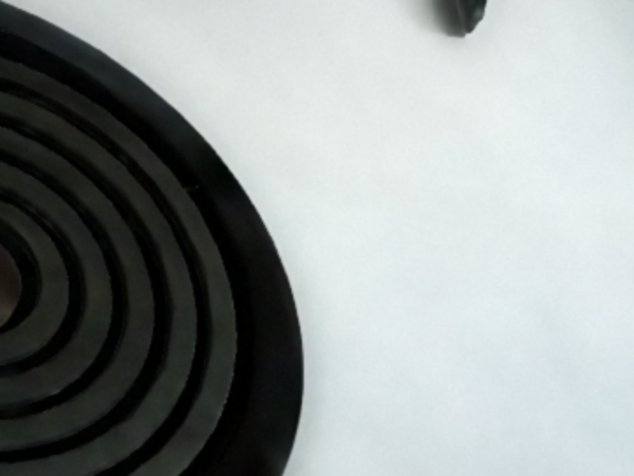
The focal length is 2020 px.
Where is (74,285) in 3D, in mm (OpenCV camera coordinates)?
(-64, 12, 532)

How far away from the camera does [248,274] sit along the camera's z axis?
20.30 inches

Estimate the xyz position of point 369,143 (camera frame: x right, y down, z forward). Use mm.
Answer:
(15, -27, 581)

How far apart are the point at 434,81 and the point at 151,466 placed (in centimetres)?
19.5

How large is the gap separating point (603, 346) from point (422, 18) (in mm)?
122

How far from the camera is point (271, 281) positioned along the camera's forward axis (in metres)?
0.520

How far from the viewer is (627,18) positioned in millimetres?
673

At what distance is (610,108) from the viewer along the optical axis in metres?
0.640

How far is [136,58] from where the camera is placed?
0.558 meters

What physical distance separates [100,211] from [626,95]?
0.217 meters

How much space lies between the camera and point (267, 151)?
1.836ft

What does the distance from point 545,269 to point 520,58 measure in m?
0.084

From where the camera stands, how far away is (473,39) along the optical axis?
0.631 metres

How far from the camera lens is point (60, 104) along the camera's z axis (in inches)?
20.28

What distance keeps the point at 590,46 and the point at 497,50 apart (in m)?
0.039

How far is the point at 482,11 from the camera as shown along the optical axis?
611mm

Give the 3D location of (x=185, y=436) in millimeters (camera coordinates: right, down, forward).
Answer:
(-31, 46, 468)
